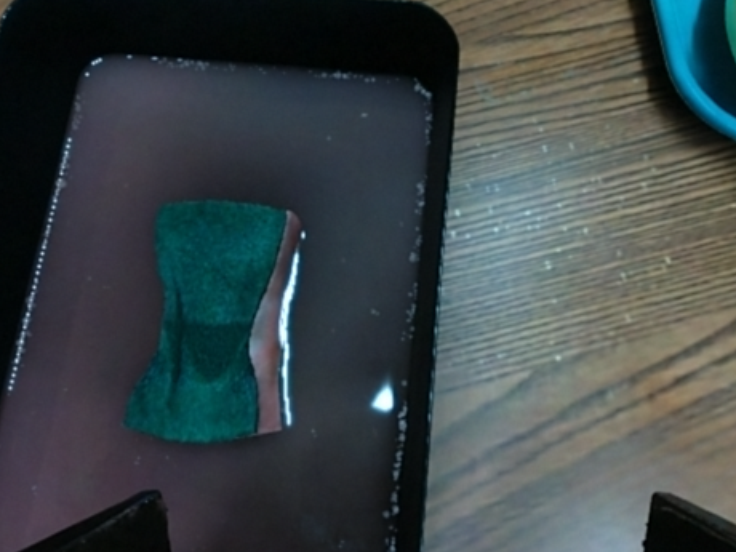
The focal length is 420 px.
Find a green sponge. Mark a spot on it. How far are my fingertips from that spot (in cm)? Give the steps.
Where the fingertips would meet: at (401, 520), depth ≈ 8.0 cm
Green sponge: at (250, 264), depth ≈ 16.5 cm
Forward = object depth - fingertip depth = 16.5 - 8.0 = 8.5 cm
Right of the fingertips ≈ -5.8 cm
Down from the fingertips ≈ -5.5 cm
Straight-line distance = sqrt(forward^2 + right^2 + down^2) = sqrt(8.5^2 + (-5.8)^2 + (-5.5)^2) = 11.7 cm
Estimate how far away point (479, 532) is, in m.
0.176
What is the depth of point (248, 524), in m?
0.169
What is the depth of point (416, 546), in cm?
13.6
